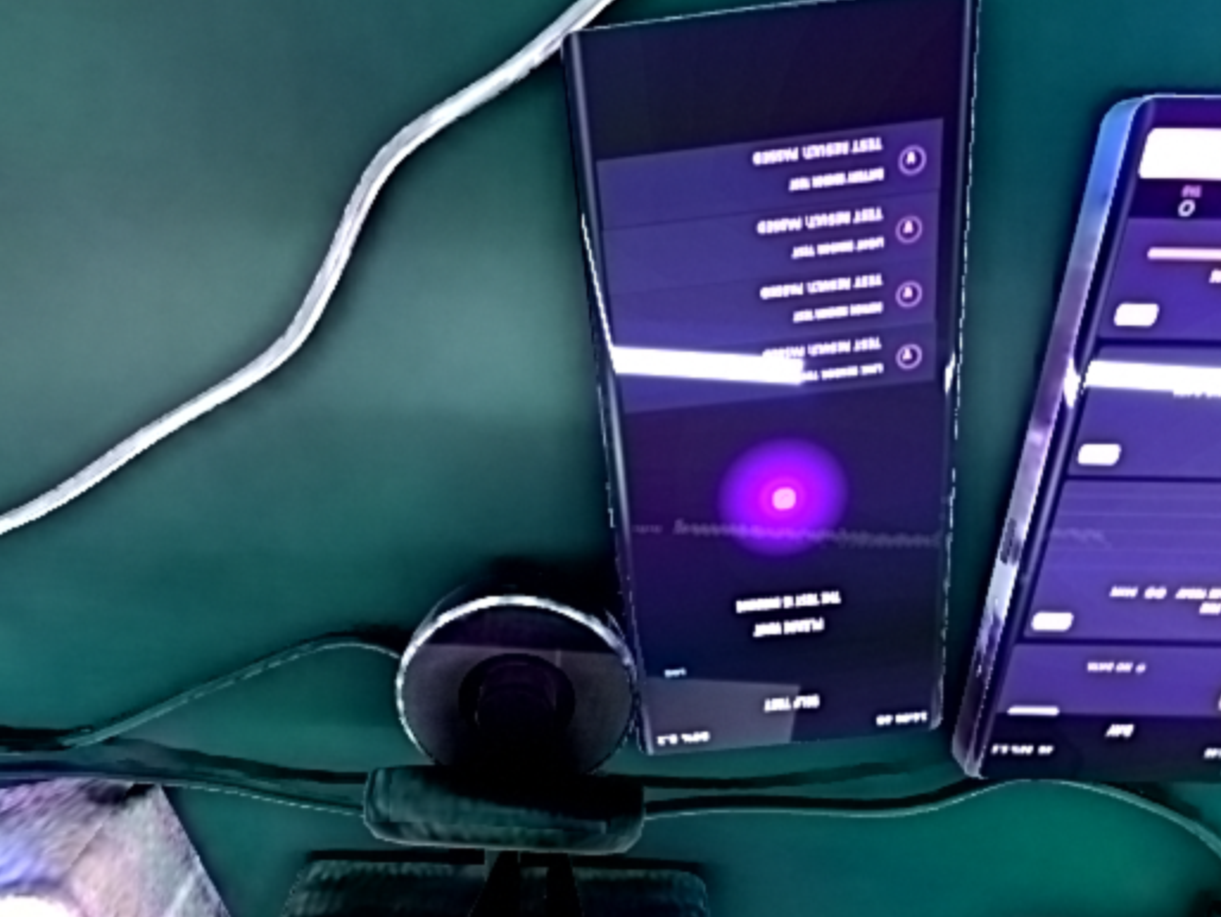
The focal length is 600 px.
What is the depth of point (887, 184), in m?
0.110
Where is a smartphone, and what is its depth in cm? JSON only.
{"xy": [754, 559], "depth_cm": 13.1}
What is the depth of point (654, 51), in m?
0.105
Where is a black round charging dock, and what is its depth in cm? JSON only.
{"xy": [476, 692], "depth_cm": 13.6}
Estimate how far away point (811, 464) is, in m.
0.125
